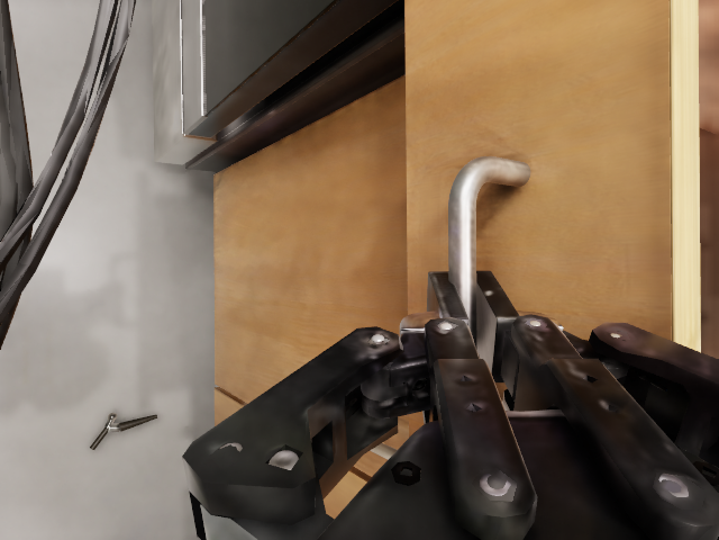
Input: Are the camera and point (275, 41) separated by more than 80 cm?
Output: no
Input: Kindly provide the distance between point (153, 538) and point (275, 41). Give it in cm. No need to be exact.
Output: Approximately 84 cm.
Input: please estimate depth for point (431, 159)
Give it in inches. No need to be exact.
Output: Roughly 8 in from the viewpoint.
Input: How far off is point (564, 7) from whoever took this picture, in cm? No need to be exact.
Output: Depth: 16 cm.
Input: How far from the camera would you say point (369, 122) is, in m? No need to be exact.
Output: 0.42 m or so.
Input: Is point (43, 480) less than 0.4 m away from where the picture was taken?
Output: no
